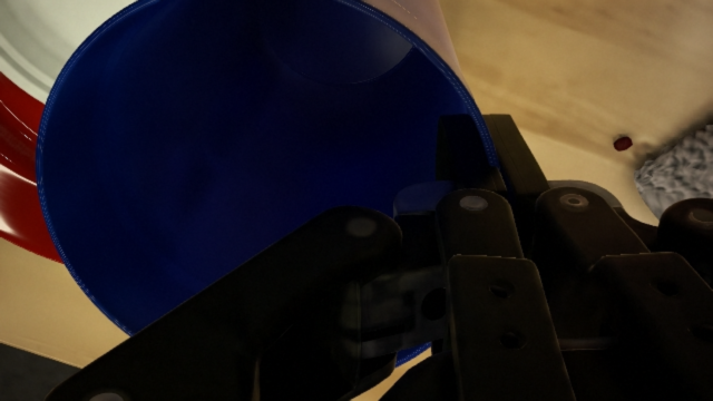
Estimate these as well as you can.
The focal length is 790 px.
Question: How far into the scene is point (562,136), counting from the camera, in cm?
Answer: roughly 37.0 cm

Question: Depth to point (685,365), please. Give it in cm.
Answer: roughly 8.5 cm

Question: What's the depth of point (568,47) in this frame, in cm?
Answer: roughly 34.9 cm

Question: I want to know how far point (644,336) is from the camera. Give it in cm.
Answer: roughly 9.2 cm

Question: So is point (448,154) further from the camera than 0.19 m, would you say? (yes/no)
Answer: no

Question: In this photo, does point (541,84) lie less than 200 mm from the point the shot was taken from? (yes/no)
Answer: no

